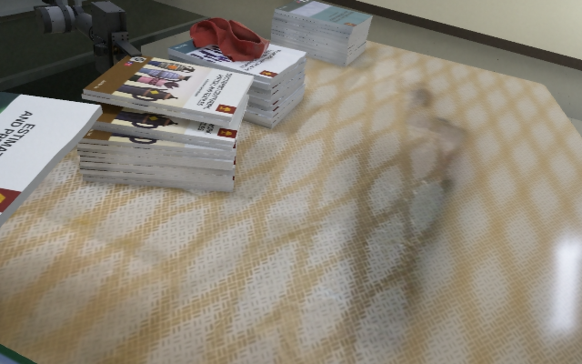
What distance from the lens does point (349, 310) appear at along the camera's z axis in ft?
2.34

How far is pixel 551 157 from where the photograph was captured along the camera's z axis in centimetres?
122.6

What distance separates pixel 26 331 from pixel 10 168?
0.749 feet

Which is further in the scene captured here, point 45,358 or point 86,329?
point 86,329

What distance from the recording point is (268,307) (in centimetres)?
69.7

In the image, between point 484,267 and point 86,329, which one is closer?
point 86,329

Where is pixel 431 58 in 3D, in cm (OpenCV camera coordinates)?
(51.3, -44.9, 176.9)

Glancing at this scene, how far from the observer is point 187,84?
3.113ft

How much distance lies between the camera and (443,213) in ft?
3.13

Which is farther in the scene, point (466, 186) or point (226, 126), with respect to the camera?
point (466, 186)

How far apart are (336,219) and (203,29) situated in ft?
2.04

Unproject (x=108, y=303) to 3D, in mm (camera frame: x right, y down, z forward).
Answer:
(-250, 166, 664)

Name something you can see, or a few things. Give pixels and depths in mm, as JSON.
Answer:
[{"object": "teal textbook", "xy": [304, 13], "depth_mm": 1581}, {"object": "red cloth", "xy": [248, 48], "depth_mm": 1153}]

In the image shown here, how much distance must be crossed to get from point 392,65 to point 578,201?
2.556ft

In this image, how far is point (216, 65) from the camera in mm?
1116

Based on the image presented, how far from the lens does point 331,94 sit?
1.37 metres

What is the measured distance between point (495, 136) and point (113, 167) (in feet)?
3.15

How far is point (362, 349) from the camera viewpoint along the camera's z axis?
2.158ft
